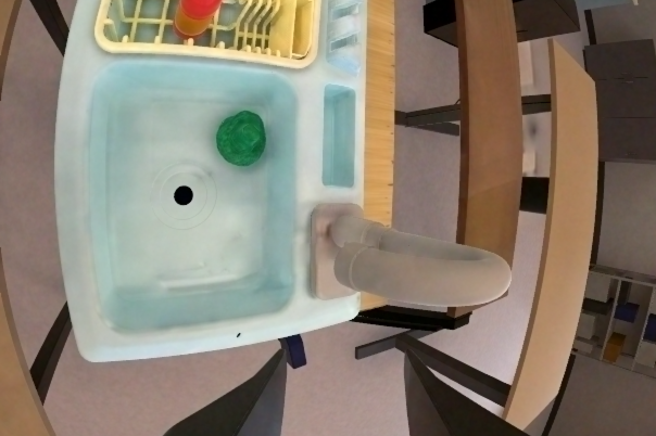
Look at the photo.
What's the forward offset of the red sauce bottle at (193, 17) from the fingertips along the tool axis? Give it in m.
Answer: 0.074 m.
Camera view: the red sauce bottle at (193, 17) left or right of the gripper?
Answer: Left.
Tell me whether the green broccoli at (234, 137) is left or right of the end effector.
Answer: Left.
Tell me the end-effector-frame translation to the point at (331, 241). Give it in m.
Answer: 0.013 m left, 0.039 m up and 0.155 m forward.
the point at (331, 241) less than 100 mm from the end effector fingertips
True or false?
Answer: False.
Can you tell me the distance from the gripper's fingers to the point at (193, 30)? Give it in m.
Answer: 0.268 m.
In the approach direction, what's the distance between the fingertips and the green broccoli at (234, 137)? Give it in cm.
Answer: 13.4 cm.
